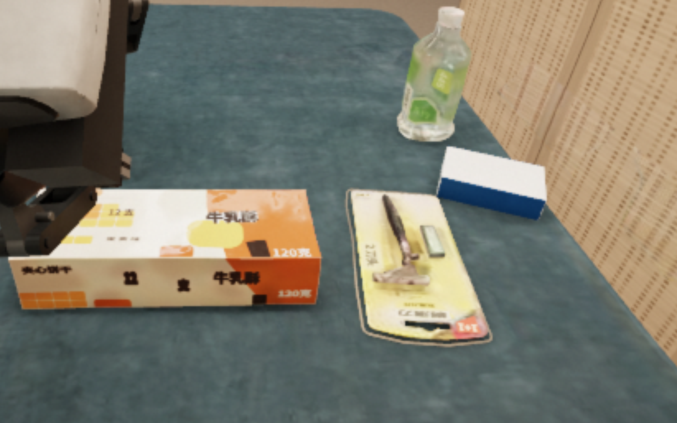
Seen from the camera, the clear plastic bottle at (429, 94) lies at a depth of 0.646 meters.
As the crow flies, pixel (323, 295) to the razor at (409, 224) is 0.127 meters.
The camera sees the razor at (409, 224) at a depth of 0.550 meters.
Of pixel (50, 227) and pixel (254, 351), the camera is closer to pixel (50, 227).
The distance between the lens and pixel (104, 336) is 0.406 meters.
